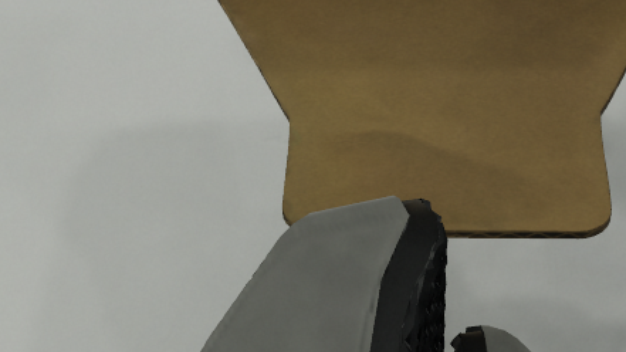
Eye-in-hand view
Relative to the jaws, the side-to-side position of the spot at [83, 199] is 3.8 inches to the left.
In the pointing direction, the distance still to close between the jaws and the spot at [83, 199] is 5.7 inches.
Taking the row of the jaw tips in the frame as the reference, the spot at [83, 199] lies above it.
